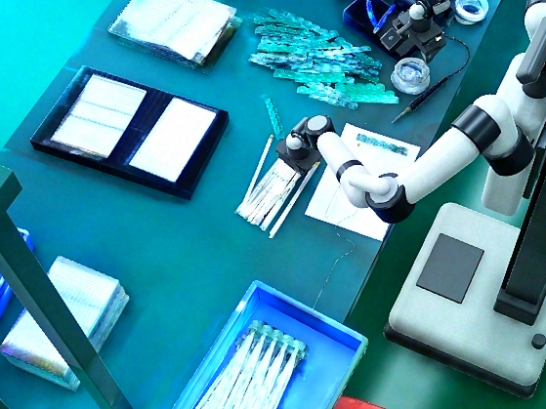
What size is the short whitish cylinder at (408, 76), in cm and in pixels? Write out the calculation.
True size ≈ 11.0 cm
Edges: (390, 76), (429, 76)
Size in the image = 429 − 390 = 39 px
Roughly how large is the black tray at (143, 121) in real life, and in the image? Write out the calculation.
True size ≈ 43.9 cm
Edges: (54, 105), (211, 157)
Size in the image = √((211 − 54)² + (157 − 105)²) = 165 px
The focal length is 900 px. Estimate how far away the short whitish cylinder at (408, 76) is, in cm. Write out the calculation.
Distance = focal length × true size / size in the image = 900 × 11.0 / 39 = 253.8 cm
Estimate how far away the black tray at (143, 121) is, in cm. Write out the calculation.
Distance = focal length × true size / size in the image = 900 × 43.9 / 165 = 239.5 cm
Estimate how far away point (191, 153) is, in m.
2.239
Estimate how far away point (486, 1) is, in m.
2.536
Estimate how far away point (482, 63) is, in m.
3.433
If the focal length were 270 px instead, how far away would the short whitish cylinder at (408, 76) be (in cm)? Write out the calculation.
Distance = focal length × true size / size in the image = 270 × 11.0 / 39 = 76.2 cm
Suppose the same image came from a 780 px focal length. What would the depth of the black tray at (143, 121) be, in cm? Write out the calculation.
Distance = focal length × true size / size in the image = 780 × 43.9 / 165 = 207.5 cm
